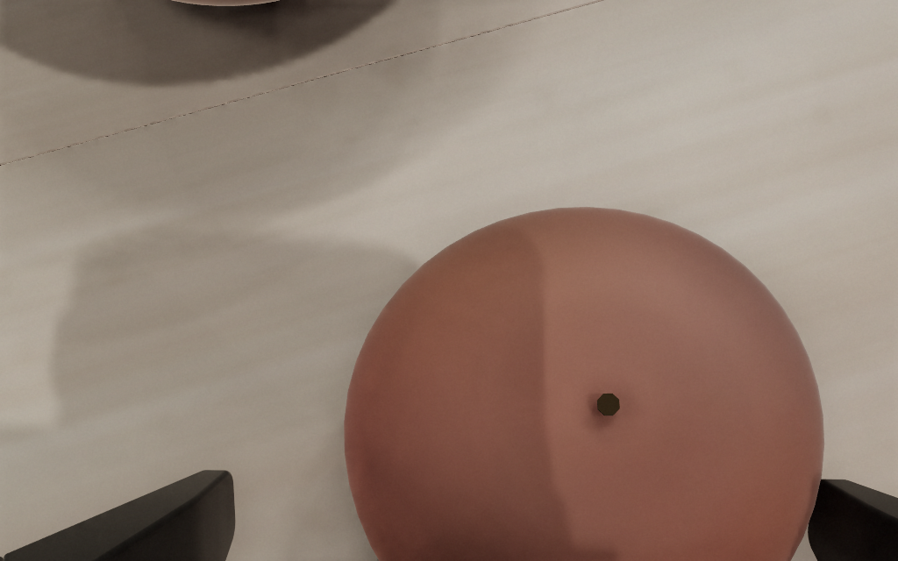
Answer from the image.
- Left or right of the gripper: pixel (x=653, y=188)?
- Right.
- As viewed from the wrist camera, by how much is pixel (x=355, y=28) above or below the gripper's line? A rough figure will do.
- Up by 3 inches.
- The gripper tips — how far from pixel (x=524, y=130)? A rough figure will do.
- 4 inches.
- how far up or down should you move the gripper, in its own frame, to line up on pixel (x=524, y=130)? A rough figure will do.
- Up by 2 inches.
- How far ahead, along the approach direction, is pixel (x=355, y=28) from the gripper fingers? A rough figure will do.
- 3 inches.
